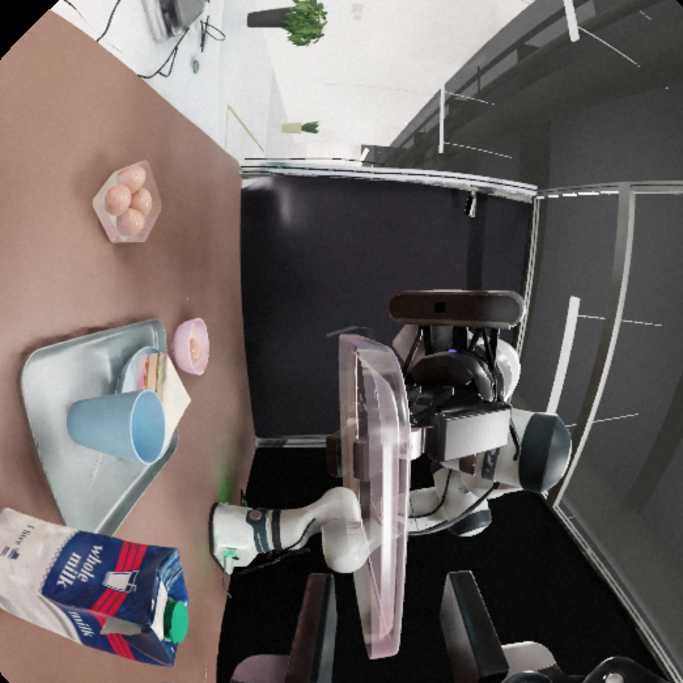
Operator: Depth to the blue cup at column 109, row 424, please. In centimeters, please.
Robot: 27.1 centimeters.
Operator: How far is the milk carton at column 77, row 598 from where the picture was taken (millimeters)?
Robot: 111 millimeters.
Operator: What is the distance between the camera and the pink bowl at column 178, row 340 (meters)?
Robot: 0.594 meters.
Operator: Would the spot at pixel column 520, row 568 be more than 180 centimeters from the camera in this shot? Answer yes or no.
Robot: No.
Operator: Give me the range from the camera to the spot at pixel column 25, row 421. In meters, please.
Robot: 0.208 meters.
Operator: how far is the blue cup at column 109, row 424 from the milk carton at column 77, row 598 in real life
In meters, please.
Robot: 0.188 meters.
